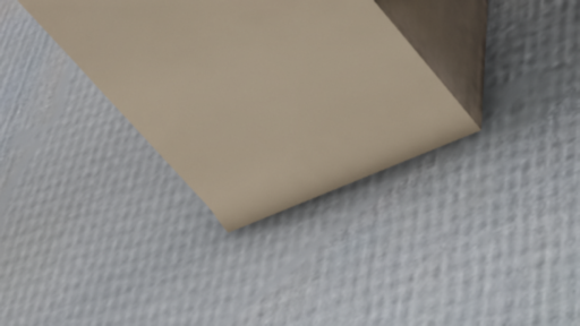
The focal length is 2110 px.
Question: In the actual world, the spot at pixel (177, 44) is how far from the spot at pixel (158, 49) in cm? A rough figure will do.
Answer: 1 cm

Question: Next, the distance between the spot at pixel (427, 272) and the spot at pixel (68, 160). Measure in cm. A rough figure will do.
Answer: 35 cm

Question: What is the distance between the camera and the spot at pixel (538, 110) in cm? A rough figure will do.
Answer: 102 cm

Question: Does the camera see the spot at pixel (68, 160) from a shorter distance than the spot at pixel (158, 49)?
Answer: no

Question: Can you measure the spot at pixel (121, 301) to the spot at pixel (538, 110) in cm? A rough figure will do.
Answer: 25 cm

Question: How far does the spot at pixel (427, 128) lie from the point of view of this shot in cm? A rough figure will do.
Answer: 104 cm

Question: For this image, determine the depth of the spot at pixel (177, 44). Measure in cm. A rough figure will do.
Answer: 102 cm

